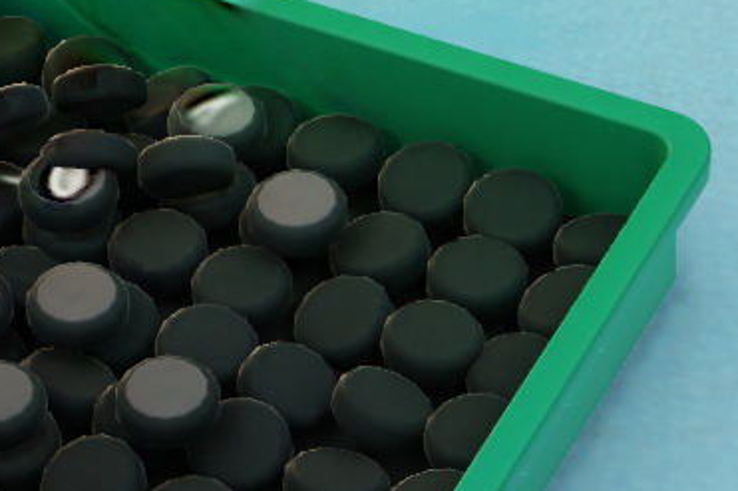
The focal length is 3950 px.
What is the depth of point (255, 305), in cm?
169.0
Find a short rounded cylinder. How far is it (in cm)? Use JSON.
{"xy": [180, 390], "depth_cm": 162.7}
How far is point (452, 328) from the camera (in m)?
1.670
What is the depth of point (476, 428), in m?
1.628
